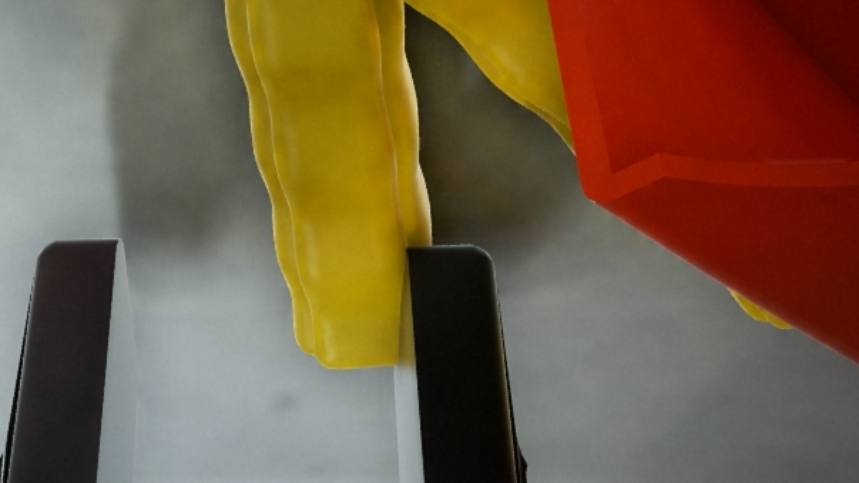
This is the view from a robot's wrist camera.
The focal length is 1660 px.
forward end effector travel left to point column 637, row 429: 1 centimetre
point column 637, row 429 side-to-side offset from the jaws: right by 4 centimetres
